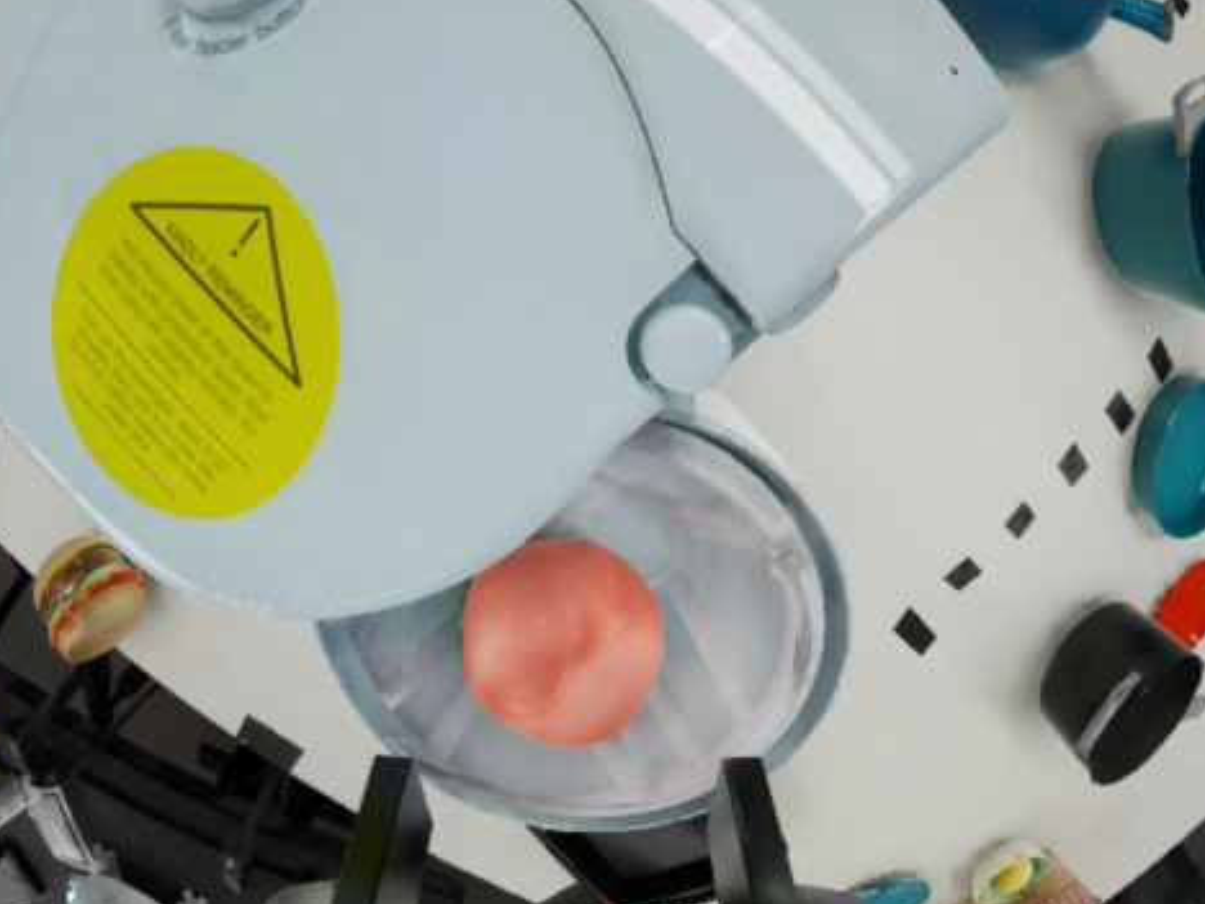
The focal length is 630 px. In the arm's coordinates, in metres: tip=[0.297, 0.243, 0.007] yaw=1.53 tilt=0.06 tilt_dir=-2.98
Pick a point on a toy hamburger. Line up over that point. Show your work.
Toy hamburger: at (101, 616)
Going straight down, the gripper lands at: (573, 683)
Gap right in the image ≈ -0.281 m
Gap up in the image ≈ -0.080 m (measured in the arm's xy plane; from this camera angle, the point appears above the landing spot)
Image right, in the arm's axes = (cos(yaw), sin(yaw)) = (cos(1.53), sin(1.53)) = (0.041, 0.999)
Image up, in the arm's axes = (-sin(yaw), cos(yaw)) = (-0.999, 0.041)
Move = gap right × image right + gap up × image up = -0.281 × (0.041, 0.999) + (-0.080) × (-0.999, 0.041) = (0.068, -0.284) m
New position = tip + move = (0.297, 0.243) + (0.068, -0.284) = (0.365, -0.041) m
Length of the move = √(0.068² + (-0.284)²) = 0.292 m
Already lined up (within 0.02 m)? 0.292 ≥ 0.02, so no
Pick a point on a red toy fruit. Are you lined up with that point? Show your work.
Red toy fruit: at (552, 655)
Going straight down, the gripper lands at: (573, 683)
Gap right in the image ≈ -0.004 m
Gap up in the image ≈ 0.006 m
Image right, in the arm's axes = (cos(yaw), sin(yaw)) = (cos(1.53), sin(1.53)) = (0.041, 0.999)
Image up, in the arm's axes = (-sin(yaw), cos(yaw)) = (-0.999, 0.041)
Move = gap right × image right + gap up × image up = -0.004 × (0.041, 0.999) + 0.006 × (-0.999, 0.041) = (-0.006, -0.004) m
New position = tip + move = (0.297, 0.243) + (-0.006, -0.004) = (0.291, 0.239) m
Length of the move = √((-0.006)² + (-0.004)²) = 0.007 m
Lined up (within 0.02 m)? 0.007 < 0.02, so yes
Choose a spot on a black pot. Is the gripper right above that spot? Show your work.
Black pot: at (1090, 683)
Going straight down, the gripper lands at: (573, 683)
Gap right in the image ≈ 0.321 m
Gap up in the image ≈ -0.126 m
Image right, in the arm's axes = (cos(yaw), sin(yaw)) = (cos(1.53), sin(1.53)) = (0.041, 0.999)
Image up, in the arm's axes = (-sin(yaw), cos(yaw)) = (-0.999, 0.041)
Move = gap right × image right + gap up × image up = 0.321 × (0.041, 0.999) + (-0.126) × (-0.999, 0.041) = (0.139, 0.316) m
New position = tip + move = (0.297, 0.243) + (0.139, 0.316) = (0.436, 0.559) m
Length of the move = √(0.139² + 0.316²) = 0.345 m
Lined up (within 0.02 m)? 0.345 ≥ 0.02, so no
